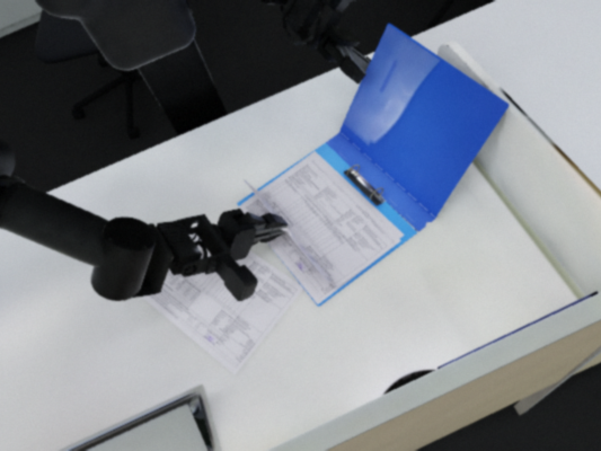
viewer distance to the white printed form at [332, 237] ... 1024 mm
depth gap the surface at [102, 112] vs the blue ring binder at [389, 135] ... 1391 mm
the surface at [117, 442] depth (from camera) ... 862 mm
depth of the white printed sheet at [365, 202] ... 1056 mm
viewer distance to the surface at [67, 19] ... 2058 mm
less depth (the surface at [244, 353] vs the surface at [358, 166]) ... The surface at [244, 353]
